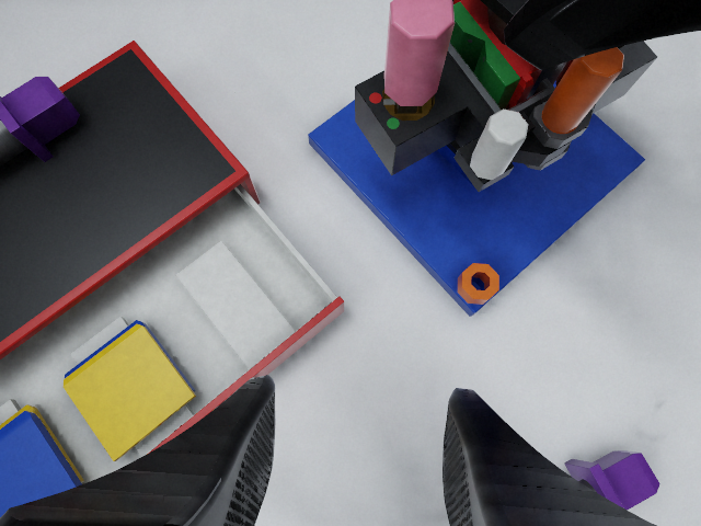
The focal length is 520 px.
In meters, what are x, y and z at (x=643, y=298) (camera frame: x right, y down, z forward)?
(0.171, 0.021, 0.302)

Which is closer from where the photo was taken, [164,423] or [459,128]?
[459,128]

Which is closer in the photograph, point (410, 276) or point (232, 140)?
point (410, 276)

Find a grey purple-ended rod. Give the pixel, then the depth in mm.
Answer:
(27, 124), 255 mm

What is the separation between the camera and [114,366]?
0.871ft

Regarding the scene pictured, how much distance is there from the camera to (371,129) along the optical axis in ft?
0.728

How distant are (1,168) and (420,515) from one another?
0.285 m

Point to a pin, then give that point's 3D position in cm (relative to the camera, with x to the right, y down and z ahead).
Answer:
(572, 105), at (8.0, -5.7, 18.7)

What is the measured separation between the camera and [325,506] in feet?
0.881

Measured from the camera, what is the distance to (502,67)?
200 mm

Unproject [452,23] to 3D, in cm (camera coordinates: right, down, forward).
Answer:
(3.2, -7.5, 16.2)

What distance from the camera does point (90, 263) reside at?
0.260 meters

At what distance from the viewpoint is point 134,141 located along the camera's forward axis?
0.916 feet

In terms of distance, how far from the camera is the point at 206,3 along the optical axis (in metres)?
0.357

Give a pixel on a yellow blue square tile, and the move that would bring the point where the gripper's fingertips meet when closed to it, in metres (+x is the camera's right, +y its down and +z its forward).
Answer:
(102,389), offset (-0.128, 0.027, 0.137)

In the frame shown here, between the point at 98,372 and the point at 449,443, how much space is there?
21.6 cm

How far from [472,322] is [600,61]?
0.162m

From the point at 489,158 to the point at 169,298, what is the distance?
0.635 feet

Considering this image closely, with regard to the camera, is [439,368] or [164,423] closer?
[164,423]

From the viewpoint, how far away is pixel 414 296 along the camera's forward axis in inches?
11.84
